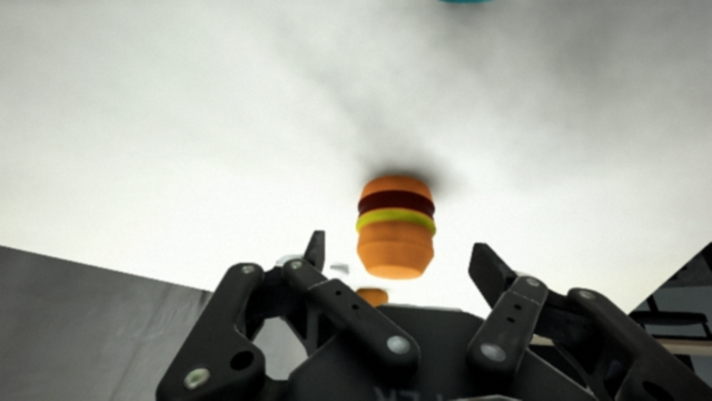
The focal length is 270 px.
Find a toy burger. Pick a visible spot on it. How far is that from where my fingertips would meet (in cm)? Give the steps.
Where the fingertips would meet: at (395, 241), depth ≈ 17.6 cm
Toy burger: at (382, 206), depth ≈ 16.9 cm
Ahead = object depth − fingertip depth = 16.9 − 17.6 = -0.7 cm
Right of the fingertips ≈ -0.9 cm
Down from the fingertips ≈ -2.2 cm
Straight-line distance = √(ahead² + right² + down²) = √((-0.7)² + (-0.9)² + (-2.2)²) = 2.5 cm
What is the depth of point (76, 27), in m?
0.11
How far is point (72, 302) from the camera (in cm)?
103.2
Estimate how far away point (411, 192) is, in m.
0.17
